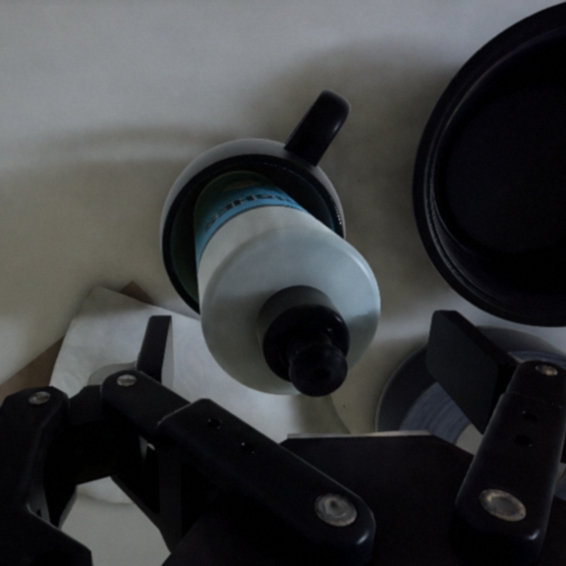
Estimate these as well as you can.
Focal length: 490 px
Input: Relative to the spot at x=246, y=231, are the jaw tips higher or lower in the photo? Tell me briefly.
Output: In the photo, the jaw tips appear lower than the spot at x=246, y=231.
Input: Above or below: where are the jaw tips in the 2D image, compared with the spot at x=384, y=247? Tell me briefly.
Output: The jaw tips appear below the spot at x=384, y=247 in the 2D image.
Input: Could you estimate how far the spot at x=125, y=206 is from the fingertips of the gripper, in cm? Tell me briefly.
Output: That's about 20.9 cm.
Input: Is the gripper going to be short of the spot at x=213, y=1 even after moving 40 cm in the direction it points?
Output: No.
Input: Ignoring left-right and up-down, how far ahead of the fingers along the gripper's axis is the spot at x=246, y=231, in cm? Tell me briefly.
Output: The spot at x=246, y=231 is 0.6 cm ahead.
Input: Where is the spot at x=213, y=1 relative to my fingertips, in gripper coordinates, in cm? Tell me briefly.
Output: Move 2.4 cm left, 13.3 cm up and 19.7 cm forward.
